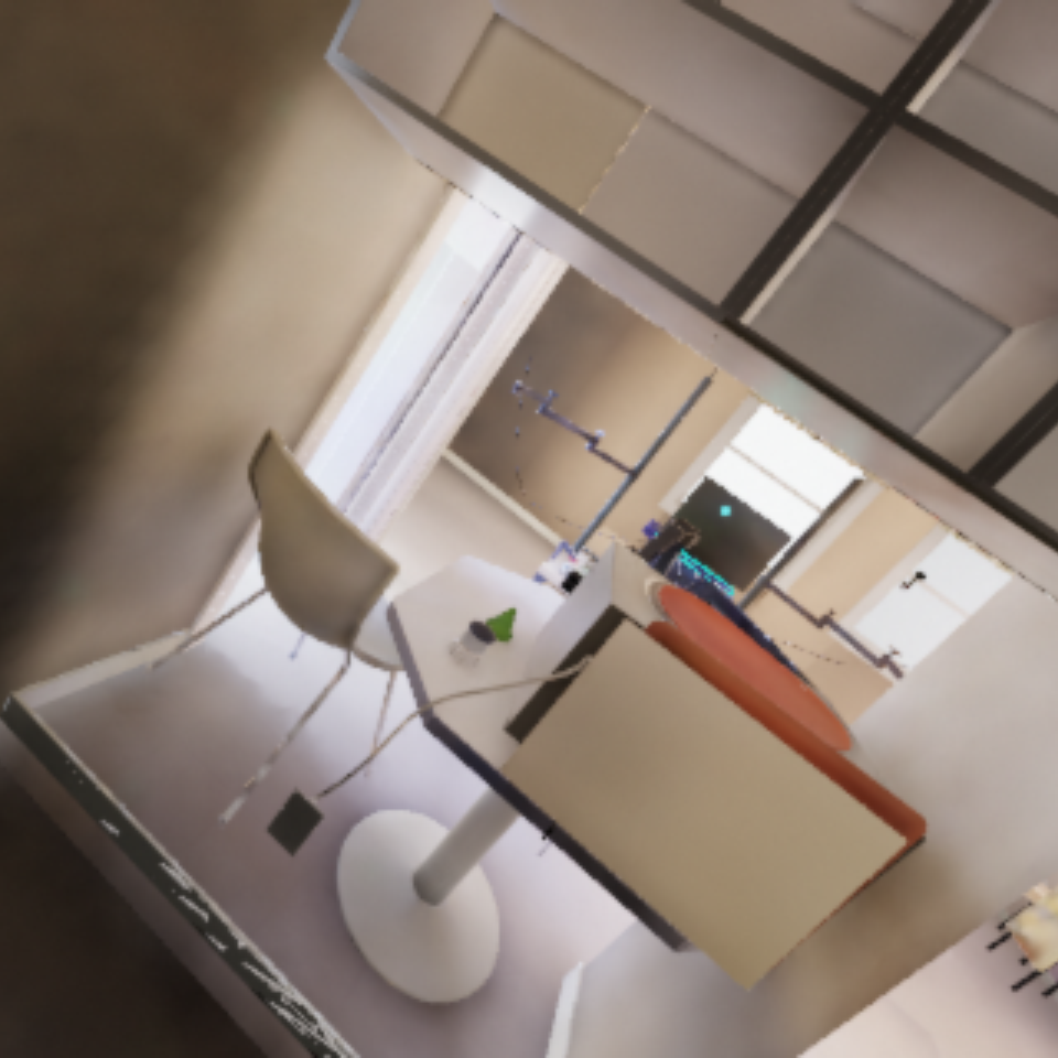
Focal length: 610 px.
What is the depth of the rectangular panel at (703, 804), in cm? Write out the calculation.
Actual size ≈ 30.6 cm
Endpoints: (634, 888), (767, 729)
Apparent size = √((767 - 634)² + (888 - 729)²) = 207 px
Distance from the camera = focal length · actual size / apparent size = 610 · 30.6 / 207 = 90.2 cm
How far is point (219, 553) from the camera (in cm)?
158.8
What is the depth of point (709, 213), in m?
1.01
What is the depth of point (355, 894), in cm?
142.6
